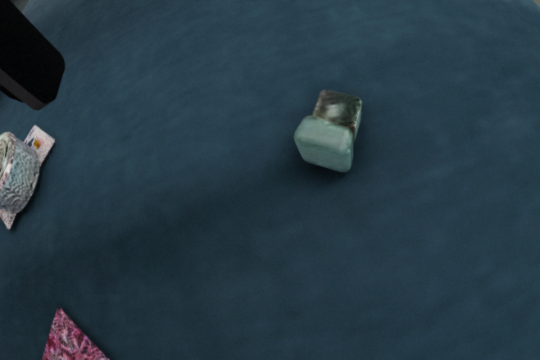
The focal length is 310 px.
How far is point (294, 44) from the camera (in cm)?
18.6
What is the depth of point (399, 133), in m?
0.155
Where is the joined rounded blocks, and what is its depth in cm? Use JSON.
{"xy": [328, 128], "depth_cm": 13.1}
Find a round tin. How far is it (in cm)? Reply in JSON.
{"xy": [29, 162], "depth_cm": 16.5}
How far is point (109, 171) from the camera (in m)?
0.169
